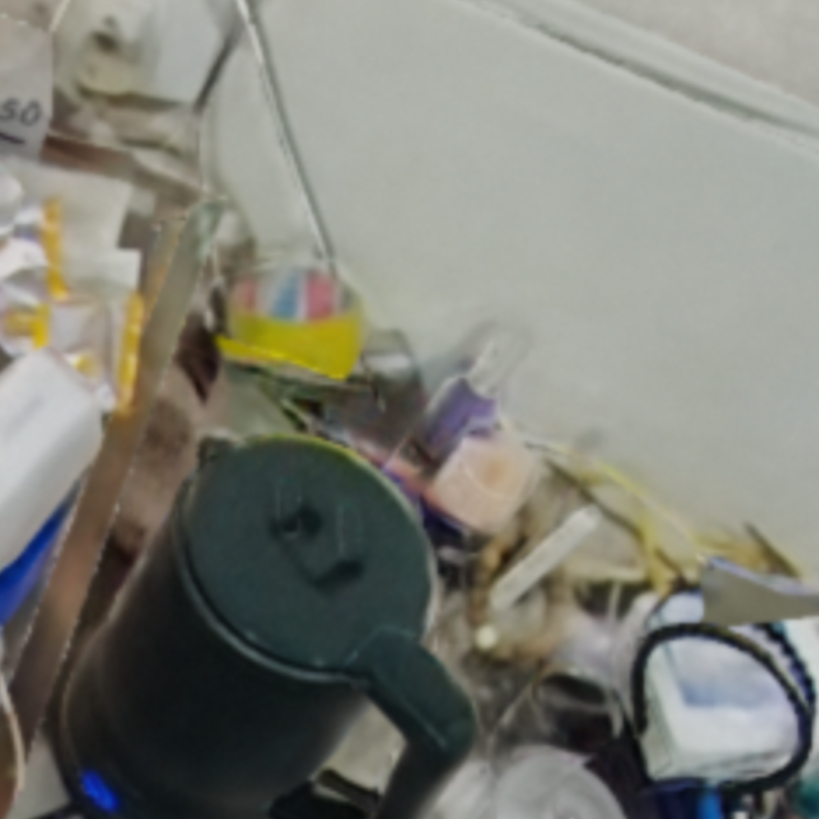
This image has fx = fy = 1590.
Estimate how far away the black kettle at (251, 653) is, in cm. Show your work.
Physical size ≈ 19.9 cm
Edges: (122, 587), (465, 763)
Size in pixels = √((465 - 122)² + (763 - 587)²) = 386 px
Depth = focal length · physical size / size in pixels = 1590 · 19.9 / 386 = 82.0 cm
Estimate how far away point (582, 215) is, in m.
0.99
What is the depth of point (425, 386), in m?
1.14
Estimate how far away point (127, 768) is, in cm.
88.4
